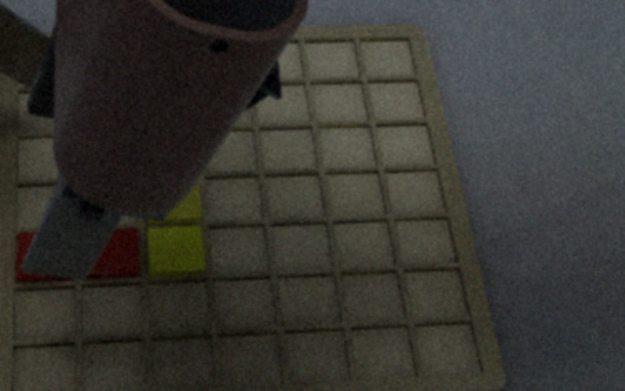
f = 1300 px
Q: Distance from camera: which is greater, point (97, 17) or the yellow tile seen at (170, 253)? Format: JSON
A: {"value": "yellow tile seen at (170, 253)"}
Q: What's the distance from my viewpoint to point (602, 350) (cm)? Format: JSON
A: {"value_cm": 59.6}
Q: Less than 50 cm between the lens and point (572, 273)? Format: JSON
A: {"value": false}
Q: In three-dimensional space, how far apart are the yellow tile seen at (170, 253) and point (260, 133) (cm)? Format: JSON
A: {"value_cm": 8.8}
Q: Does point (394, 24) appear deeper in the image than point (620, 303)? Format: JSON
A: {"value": true}
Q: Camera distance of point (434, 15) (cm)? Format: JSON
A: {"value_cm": 71.8}
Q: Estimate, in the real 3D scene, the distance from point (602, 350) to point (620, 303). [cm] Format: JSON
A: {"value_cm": 2.9}
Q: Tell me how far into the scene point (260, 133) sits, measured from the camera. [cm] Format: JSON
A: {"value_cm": 64.9}
